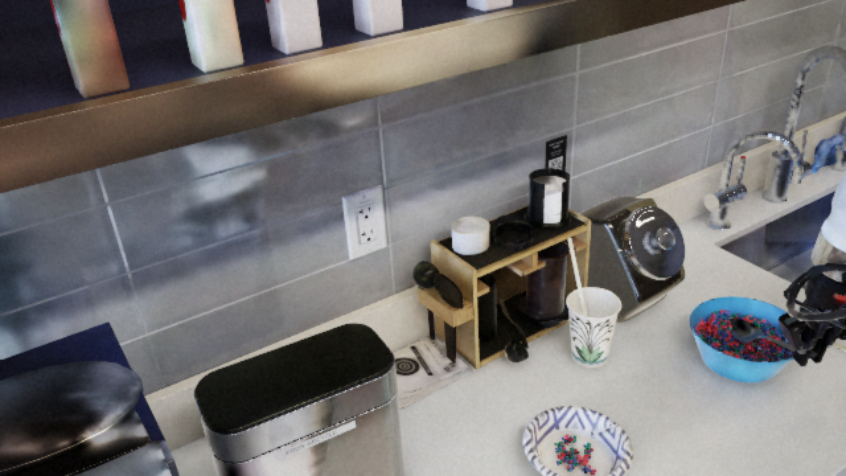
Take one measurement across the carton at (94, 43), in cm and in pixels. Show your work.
Real span ≈ 3.9 cm
Opposite edges: (65, 51), (117, 37)
Apparent span = √((117 − 65)² + (51 − 37)²) = 54 px
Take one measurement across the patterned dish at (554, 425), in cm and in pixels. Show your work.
Real span ≈ 14.9 cm
Opposite edges: (523, 440), (630, 440)
Apparent span = 630 − 523 = 107 px
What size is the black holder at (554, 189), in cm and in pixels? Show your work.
Real span ≈ 10.9 cm
Opposite edges: (547, 168), (547, 229)
Apparent span = 229 − 168 = 61 px
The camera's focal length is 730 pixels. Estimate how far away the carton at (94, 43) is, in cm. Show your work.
Distance from the camera = focal length × real span / apparent span = 730 × 3.9 / 54 = 52.7 cm
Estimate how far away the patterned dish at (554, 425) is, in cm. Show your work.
Distance from the camera = focal length × real span / apparent span = 730 × 14.9 / 107 = 101.7 cm
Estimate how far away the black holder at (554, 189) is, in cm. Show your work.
Distance from the camera = focal length × real span / apparent span = 730 × 10.9 / 61 = 130.4 cm
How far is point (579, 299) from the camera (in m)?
1.216
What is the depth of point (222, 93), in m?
0.578
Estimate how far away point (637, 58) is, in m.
1.335
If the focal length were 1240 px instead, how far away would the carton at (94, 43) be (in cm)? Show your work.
Distance from the camera = focal length × real span / apparent span = 1240 × 3.9 / 54 = 89.6 cm
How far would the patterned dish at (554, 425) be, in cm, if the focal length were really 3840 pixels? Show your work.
Distance from the camera = focal length × real span / apparent span = 3840 × 14.9 / 107 = 534.7 cm
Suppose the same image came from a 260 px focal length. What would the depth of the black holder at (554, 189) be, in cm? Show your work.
Distance from the camera = focal length × real span / apparent span = 260 × 10.9 / 61 = 46.5 cm
